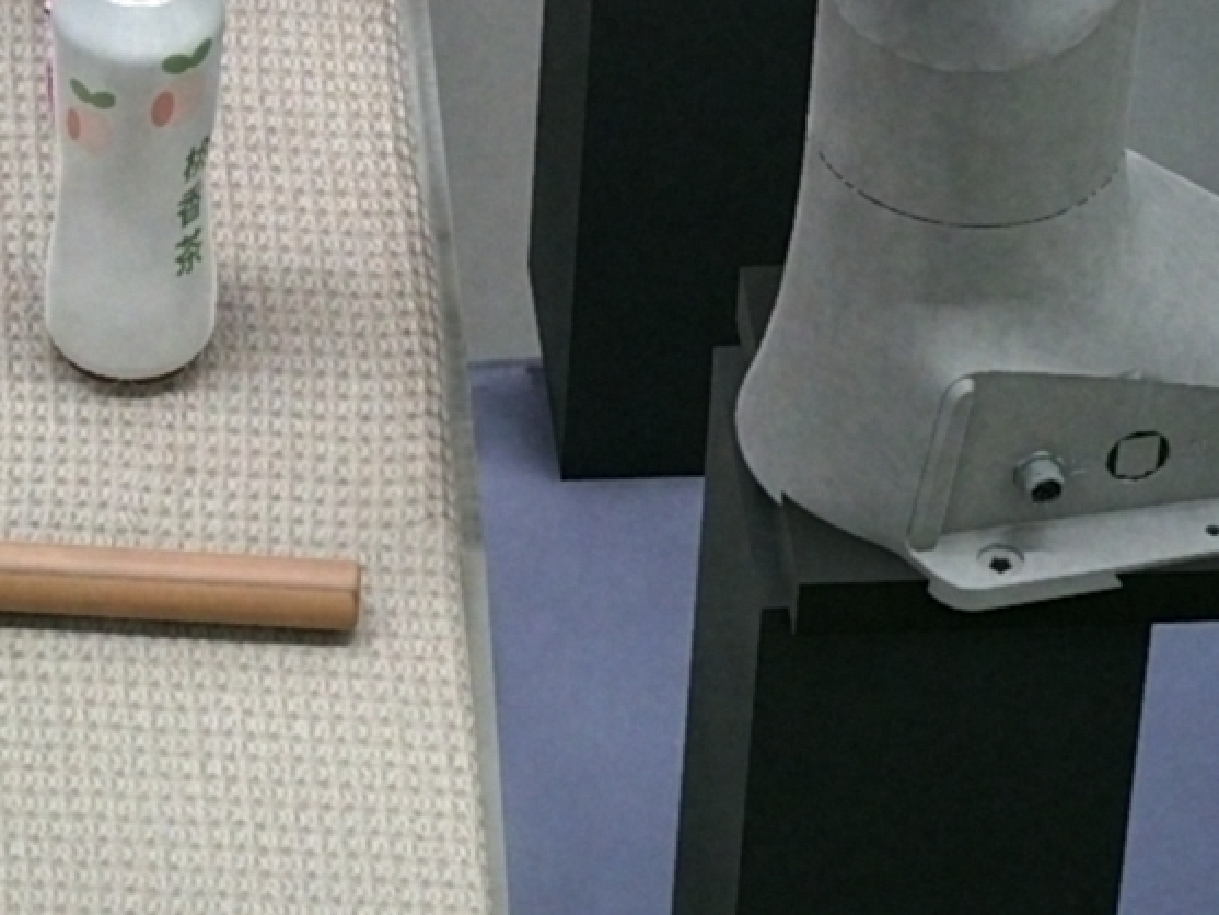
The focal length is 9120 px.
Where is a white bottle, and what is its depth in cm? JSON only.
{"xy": [134, 40], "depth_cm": 316.2}
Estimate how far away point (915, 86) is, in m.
3.077
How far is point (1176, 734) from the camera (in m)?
3.713
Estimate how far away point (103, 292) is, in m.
3.234
